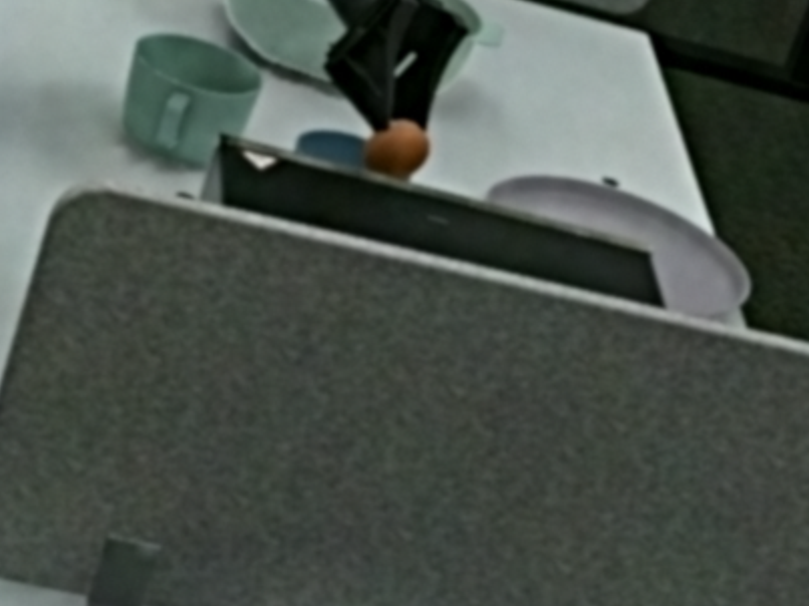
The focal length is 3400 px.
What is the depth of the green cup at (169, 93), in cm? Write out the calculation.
Actual span ≈ 12.0 cm
Endpoints: (126, 79), (248, 120)
Span in pixels = √((248 − 126)² + (120 − 79)²) = 129 px
Distance from the camera = focal length × actual span / span in pixels = 3400 × 12.0 / 129 = 316.3 cm
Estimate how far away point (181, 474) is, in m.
2.412
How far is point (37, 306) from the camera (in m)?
2.333
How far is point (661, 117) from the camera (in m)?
3.671
